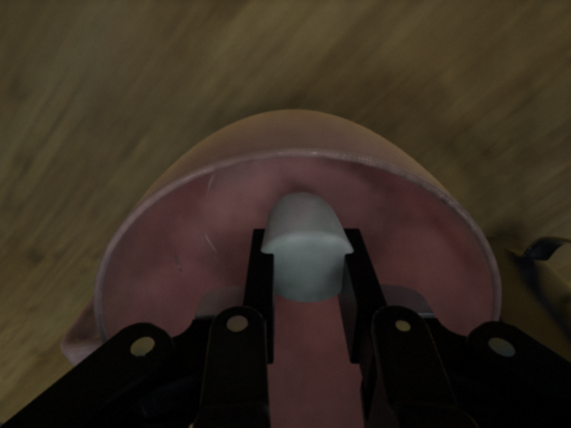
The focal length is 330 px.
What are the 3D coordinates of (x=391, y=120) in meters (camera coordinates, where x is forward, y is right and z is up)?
(0.160, 0.051, 0.046)

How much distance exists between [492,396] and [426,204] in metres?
0.08

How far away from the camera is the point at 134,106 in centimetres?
15.7

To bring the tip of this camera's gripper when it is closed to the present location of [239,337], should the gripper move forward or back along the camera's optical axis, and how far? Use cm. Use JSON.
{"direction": "back", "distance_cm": 4.9}

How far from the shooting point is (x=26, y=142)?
0.541 ft

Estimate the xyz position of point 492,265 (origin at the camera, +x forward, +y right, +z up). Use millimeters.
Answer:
(91, 57, -14)

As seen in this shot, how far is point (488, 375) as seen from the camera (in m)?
0.06

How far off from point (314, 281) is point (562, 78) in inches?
6.00

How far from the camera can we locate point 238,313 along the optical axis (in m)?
0.07

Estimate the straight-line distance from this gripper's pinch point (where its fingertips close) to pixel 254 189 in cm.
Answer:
6.3

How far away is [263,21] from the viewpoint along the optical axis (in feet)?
0.46

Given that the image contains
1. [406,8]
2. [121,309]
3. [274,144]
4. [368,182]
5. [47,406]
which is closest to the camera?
[47,406]

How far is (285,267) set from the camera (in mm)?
100

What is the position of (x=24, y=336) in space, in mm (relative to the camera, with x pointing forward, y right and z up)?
(232, -185, -87)

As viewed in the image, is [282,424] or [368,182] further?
[368,182]

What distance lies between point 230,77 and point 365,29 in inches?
2.47

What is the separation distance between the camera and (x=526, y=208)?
0.18m

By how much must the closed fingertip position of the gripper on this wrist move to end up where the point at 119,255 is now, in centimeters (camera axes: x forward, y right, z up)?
(-1.3, -5.9, 0.1)

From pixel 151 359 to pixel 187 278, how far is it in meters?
0.11

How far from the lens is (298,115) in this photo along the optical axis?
107 millimetres

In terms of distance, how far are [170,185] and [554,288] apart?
0.579 feet

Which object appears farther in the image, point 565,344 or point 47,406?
point 565,344

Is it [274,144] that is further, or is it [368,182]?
[368,182]

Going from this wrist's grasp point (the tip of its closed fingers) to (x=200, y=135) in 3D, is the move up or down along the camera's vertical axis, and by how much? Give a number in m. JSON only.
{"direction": "up", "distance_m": 0.053}

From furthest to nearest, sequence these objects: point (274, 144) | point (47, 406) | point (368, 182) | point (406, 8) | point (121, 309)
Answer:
point (368, 182) → point (406, 8) → point (121, 309) → point (274, 144) → point (47, 406)

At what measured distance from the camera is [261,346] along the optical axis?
66mm
